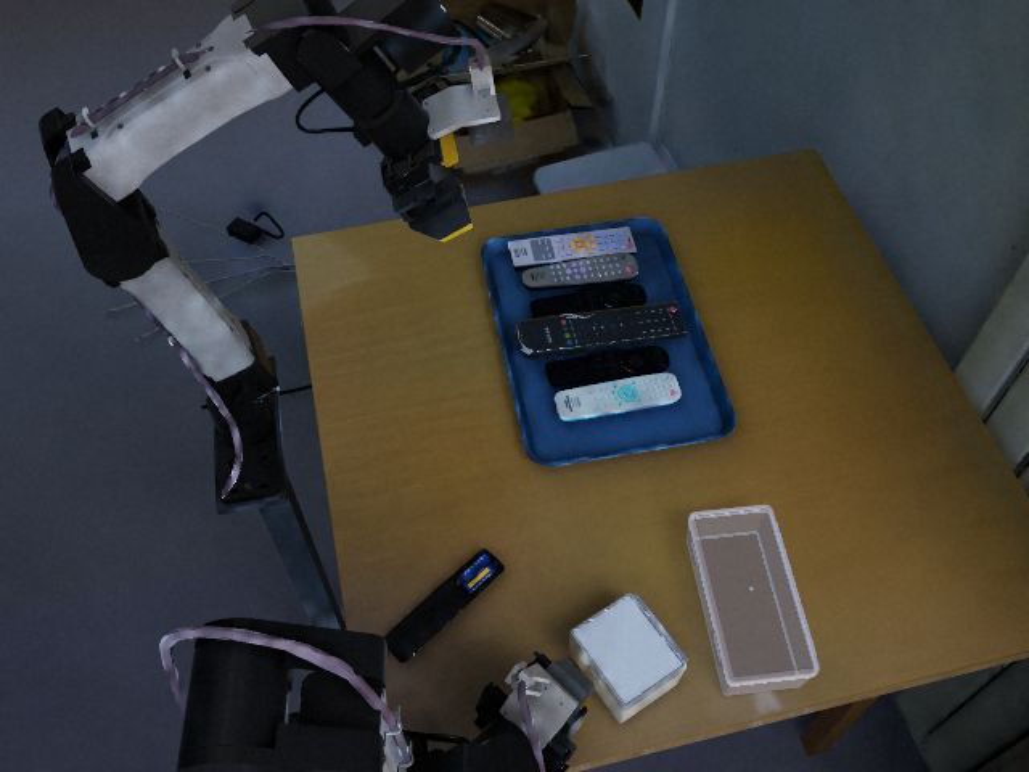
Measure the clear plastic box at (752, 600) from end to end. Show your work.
True size ≈ 19.2 cm
Endpoints: (730, 508), (773, 689)
Apparent size = √((773 - 730)² + (689 - 508)²) = 186 px
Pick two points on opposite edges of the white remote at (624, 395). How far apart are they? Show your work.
True size ≈ 15.3 cm
Endpoints: (556, 408), (678, 385)
Apparent size = √((678 - 556)² + (408 - 385)²) = 124 px
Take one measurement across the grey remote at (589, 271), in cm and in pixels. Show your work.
True size ≈ 15.7 cm
Endpoints: (522, 280), (637, 265)
Apparent size = √((637 - 522)² + (280 - 265)²) = 116 px
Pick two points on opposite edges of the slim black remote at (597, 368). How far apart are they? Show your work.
True size ≈ 15.7 cm
Endpoints: (546, 377), (668, 356)
Apparent size = √((668 - 546)² + (377 - 356)²) = 124 px
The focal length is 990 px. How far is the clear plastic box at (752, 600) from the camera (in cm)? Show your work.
Depth = focal length × true size / apparent size = 990 × 19.2 / 186 = 102.2 cm
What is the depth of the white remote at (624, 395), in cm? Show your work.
Depth = focal length × true size / apparent size = 990 × 15.3 / 124 = 122.2 cm
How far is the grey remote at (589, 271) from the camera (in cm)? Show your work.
Depth = focal length × true size / apparent size = 990 × 15.7 / 116 = 134.0 cm
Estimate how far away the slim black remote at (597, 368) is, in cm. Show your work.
Depth = focal length × true size / apparent size = 990 × 15.7 / 124 = 125.3 cm
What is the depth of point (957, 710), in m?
1.457
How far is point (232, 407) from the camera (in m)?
1.089
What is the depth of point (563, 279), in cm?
130.9
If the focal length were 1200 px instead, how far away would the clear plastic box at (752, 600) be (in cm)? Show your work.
Depth = focal length × true size / apparent size = 1200 × 19.2 / 186 = 123.9 cm
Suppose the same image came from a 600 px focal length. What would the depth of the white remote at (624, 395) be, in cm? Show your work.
Depth = focal length × true size / apparent size = 600 × 15.3 / 124 = 74.0 cm
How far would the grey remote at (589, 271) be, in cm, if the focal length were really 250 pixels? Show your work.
Depth = focal length × true size / apparent size = 250 × 15.7 / 116 = 33.8 cm
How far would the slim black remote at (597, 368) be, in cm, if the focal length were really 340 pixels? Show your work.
Depth = focal length × true size / apparent size = 340 × 15.7 / 124 = 43.0 cm
